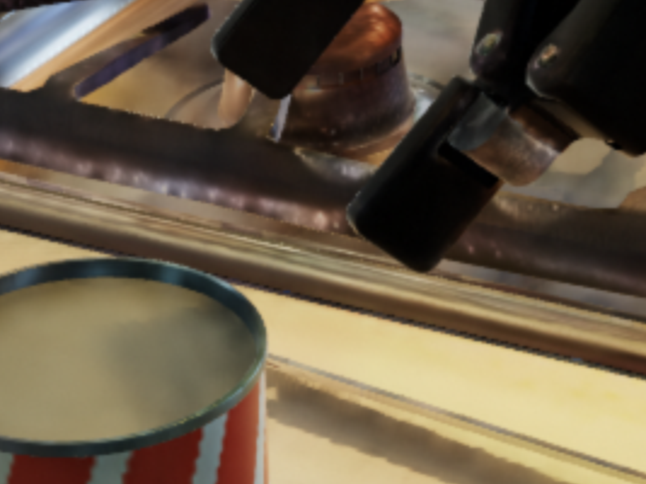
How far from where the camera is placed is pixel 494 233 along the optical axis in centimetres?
72.8

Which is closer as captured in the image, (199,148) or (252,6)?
(252,6)

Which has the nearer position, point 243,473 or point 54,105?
point 243,473

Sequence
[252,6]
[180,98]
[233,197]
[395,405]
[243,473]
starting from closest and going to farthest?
[243,473], [252,6], [395,405], [233,197], [180,98]

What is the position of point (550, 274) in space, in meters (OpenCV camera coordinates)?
(0.065, 0.009, 0.726)

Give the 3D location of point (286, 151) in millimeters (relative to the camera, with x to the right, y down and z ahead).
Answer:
(-11, -27, 757)

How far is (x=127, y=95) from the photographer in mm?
961

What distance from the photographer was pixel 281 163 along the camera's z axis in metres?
0.757

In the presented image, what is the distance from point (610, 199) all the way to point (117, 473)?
1.352ft

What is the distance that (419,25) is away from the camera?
1.011 m

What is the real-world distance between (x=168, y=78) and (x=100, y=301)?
0.437 m

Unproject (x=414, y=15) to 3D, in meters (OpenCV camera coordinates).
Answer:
(0.037, -0.091, 1.020)

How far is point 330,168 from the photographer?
0.751m

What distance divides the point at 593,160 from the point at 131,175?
19.6 centimetres

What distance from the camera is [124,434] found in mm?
496

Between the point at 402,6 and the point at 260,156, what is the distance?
0.928 feet

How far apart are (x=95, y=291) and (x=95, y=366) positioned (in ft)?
0.102

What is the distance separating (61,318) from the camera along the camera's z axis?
53.7 cm

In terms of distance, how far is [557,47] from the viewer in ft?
1.553

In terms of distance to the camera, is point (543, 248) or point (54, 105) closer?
point (543, 248)

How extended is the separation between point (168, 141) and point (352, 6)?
20.0 cm

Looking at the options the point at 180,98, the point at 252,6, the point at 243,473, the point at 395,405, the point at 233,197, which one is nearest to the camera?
the point at 243,473

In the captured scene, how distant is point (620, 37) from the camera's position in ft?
1.537
